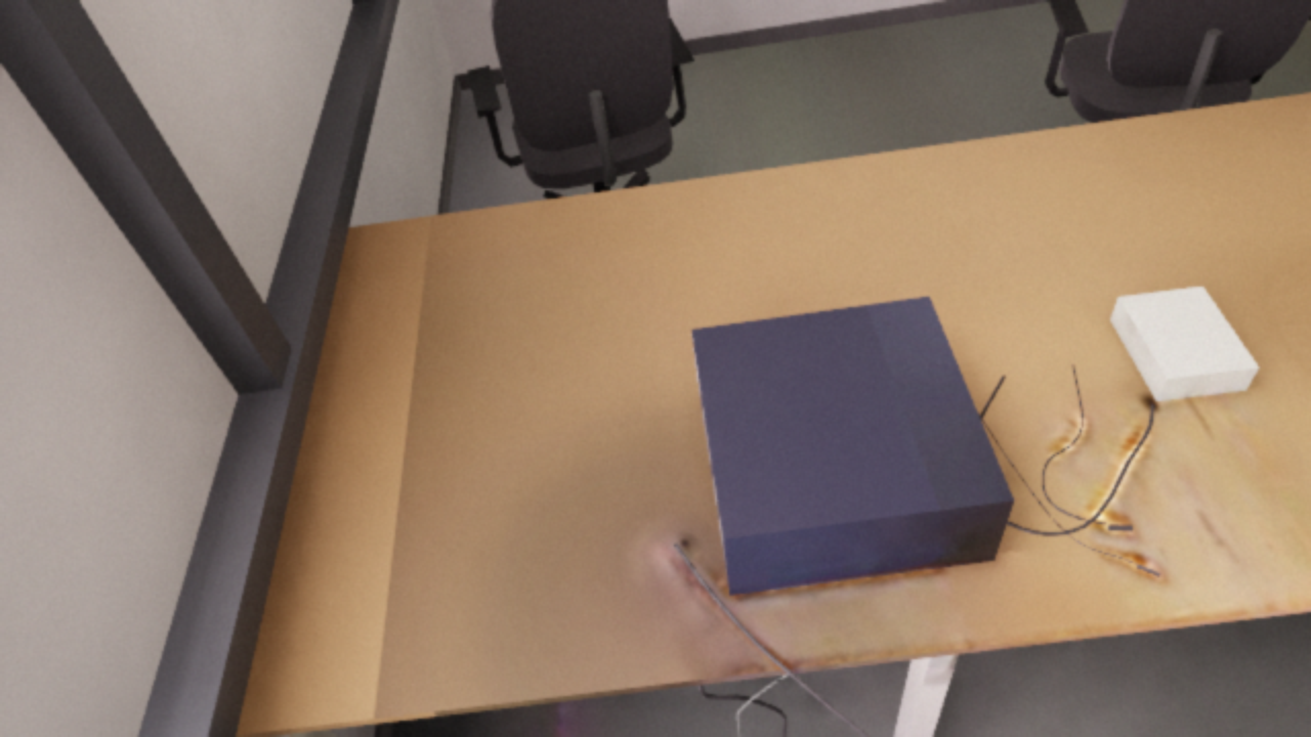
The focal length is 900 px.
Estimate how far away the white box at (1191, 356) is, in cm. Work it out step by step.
Physical span ≈ 20.9 cm
Endpoints: (1155, 293), (1213, 394)
Span in pixels = √((1213 − 1155)² + (394 − 293)²) = 116 px
Depth = focal length × physical span ÷ span in pixels = 900 × 20.9 ÷ 116 = 162.2 cm
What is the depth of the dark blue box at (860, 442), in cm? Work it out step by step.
Physical span ≈ 41.3 cm
Endpoints: (711, 463), (983, 425)
Span in pixels = √((983 − 711)² + (463 − 425)²) = 275 px
Depth = focal length × physical span ÷ span in pixels = 900 × 41.3 ÷ 275 = 135.2 cm
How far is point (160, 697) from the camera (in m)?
1.25
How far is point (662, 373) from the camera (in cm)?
173.3
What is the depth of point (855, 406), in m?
1.42
